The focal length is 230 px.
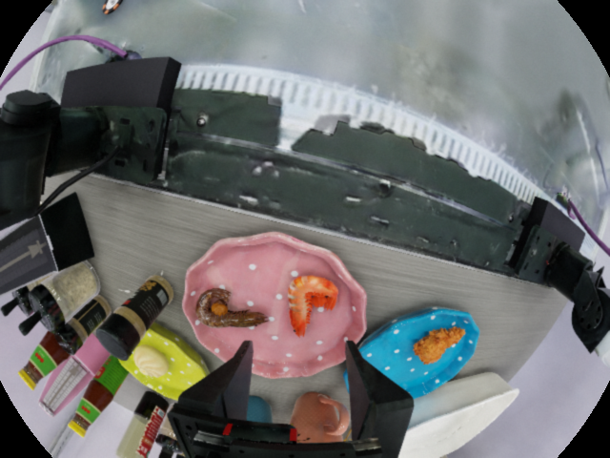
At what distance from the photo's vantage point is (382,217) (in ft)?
0.71

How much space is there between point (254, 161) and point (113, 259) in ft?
0.75

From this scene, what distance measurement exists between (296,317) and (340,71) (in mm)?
234

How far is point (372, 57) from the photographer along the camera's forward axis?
0.16m

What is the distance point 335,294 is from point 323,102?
0.574 ft

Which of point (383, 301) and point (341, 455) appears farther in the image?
point (383, 301)

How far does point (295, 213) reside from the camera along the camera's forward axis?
0.22 metres

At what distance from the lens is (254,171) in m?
0.20

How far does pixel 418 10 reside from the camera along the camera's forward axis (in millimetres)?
140

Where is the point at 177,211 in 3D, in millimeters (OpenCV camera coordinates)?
(-128, -18, 212)

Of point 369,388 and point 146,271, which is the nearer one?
point 369,388

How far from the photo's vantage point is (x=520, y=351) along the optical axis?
11.75 inches

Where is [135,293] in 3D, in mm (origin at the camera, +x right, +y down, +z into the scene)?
(-180, 69, 198)

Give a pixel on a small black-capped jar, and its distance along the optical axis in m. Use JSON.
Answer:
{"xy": [154, 299], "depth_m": 0.208}

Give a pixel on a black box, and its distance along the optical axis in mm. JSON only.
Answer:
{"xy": [72, 243], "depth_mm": 194}

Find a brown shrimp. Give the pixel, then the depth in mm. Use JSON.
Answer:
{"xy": [213, 320], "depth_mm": 223}

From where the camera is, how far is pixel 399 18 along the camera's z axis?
0.481 ft

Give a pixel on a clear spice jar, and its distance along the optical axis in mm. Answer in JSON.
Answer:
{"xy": [57, 308], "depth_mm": 159}

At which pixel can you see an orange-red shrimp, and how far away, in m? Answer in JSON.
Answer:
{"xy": [298, 315], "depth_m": 0.221}

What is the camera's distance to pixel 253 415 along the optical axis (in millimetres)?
267

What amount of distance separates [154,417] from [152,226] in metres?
0.41

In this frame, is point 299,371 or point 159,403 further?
point 159,403
